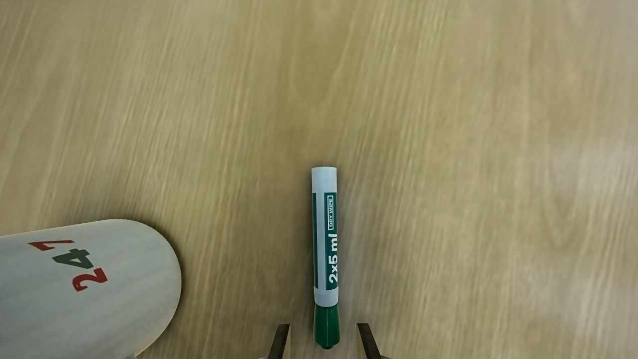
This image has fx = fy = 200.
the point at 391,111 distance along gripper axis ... 1.1 centimetres.
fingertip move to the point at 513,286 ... 13.8 centimetres right, 2.8 centimetres up and 1.1 centimetres forward.
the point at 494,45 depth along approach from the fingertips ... 0.7 centimetres.
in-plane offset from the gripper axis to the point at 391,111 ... 5.4 centimetres right and 15.9 centimetres up.
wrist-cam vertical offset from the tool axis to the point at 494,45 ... 21.3 centimetres up.
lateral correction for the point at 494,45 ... 13.7 centimetres right.
